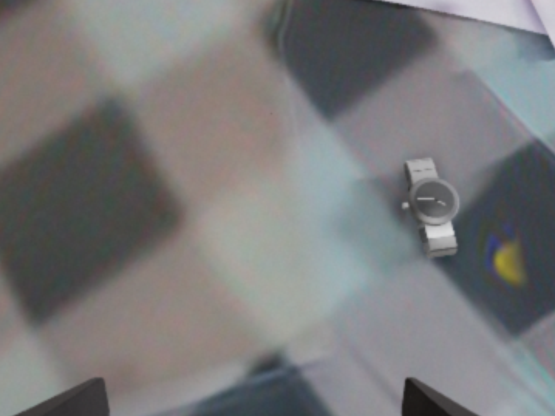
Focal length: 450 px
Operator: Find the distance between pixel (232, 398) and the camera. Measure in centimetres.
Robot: 24.8 centimetres or so.
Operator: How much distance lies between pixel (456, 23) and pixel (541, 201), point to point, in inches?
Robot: Roughly 5.7 inches.
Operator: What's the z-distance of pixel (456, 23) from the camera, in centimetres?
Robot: Pixel (456, 23) sits about 34.4 centimetres away.
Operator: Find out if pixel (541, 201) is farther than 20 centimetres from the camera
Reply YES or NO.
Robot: YES
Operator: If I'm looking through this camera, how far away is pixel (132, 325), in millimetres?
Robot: It's roughly 264 millimetres from the lens.
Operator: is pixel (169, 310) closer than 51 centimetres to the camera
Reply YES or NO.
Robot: YES
